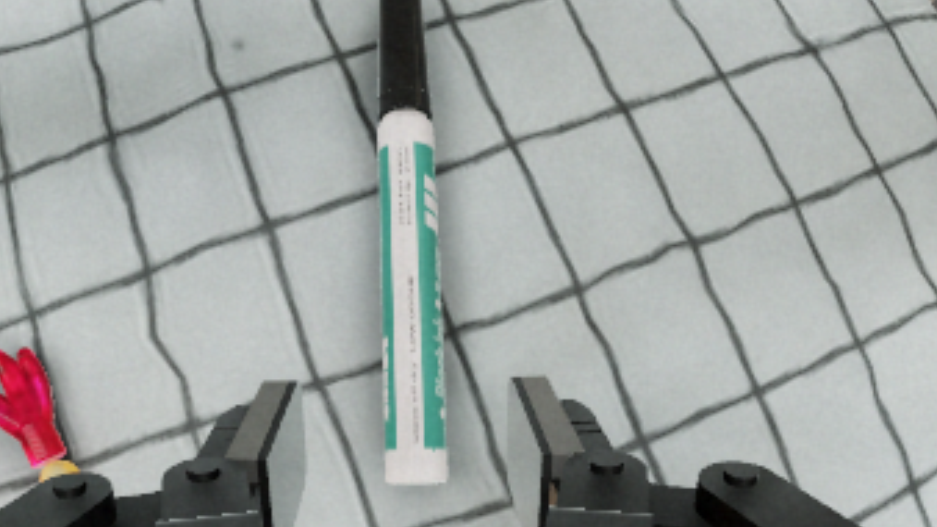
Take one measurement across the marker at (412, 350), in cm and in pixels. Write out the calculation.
True size ≈ 10.3 cm
Edges: (407, 108), (416, 485)
Size in pixels = √((416 − 407)² + (485 − 108)²) = 377 px
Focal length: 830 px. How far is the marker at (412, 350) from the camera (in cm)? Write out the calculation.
Distance from the camera = focal length × true size ÷ size in pixels = 830 × 10.3 ÷ 377 = 22.7 cm
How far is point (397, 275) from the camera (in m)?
0.22
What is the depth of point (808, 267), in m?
0.23
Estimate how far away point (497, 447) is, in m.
0.22
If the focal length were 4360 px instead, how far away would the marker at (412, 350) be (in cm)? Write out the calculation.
Distance from the camera = focal length × true size ÷ size in pixels = 4360 × 10.3 ÷ 377 = 119.1 cm
